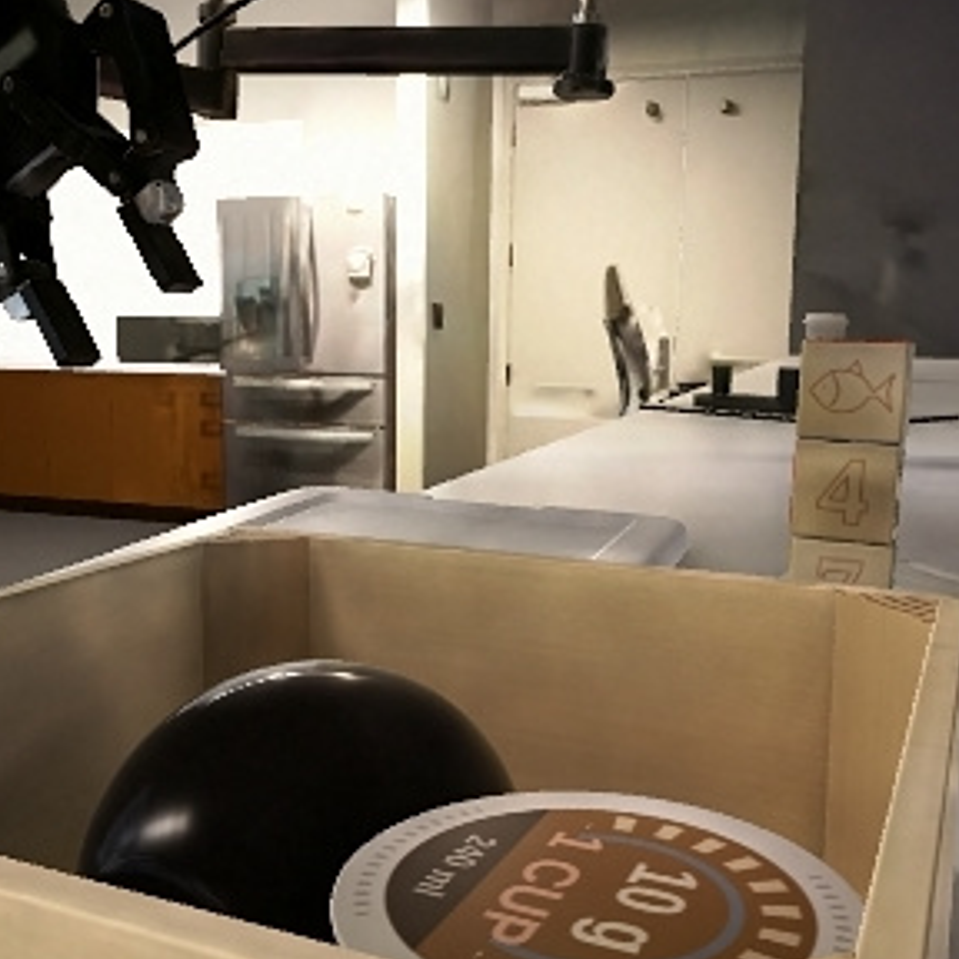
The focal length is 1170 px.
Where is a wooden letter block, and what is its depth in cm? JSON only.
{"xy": [850, 397], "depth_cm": 35.0}
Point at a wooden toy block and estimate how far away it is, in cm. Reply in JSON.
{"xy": [837, 471], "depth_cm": 35.4}
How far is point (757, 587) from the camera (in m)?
0.185
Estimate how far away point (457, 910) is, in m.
0.109
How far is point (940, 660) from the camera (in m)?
0.143
